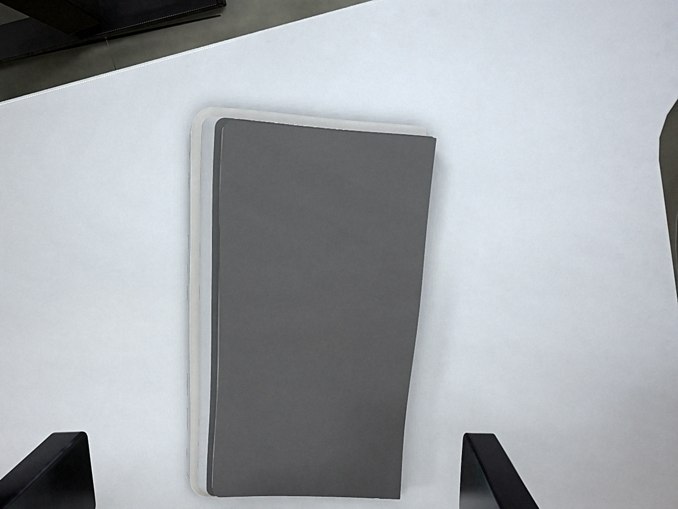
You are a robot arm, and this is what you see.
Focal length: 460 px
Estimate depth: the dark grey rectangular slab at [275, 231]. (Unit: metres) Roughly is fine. 0.18
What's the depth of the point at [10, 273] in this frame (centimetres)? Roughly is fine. 21
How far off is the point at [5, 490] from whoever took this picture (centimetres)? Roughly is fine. 8
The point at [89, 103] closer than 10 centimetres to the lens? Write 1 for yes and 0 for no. 0
